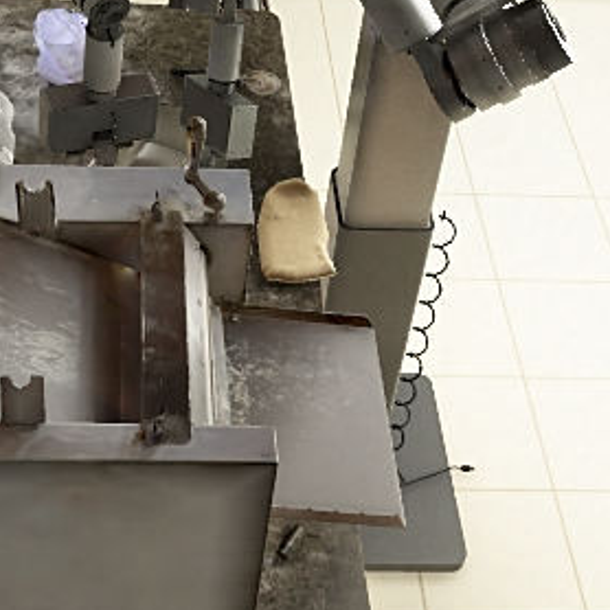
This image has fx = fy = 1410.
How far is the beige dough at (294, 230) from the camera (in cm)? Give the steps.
Actual size ≈ 11.2 cm
Endpoints: (259, 237), (326, 225)
Apparent size = √((326 - 259)² + (237 - 225)²) = 68 px
Depth = focal length × actual size / apparent size = 1410 × 11.2 / 68 = 232.2 cm
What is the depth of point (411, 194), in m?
2.264
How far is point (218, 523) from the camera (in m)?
1.462
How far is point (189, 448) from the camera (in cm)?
140.7
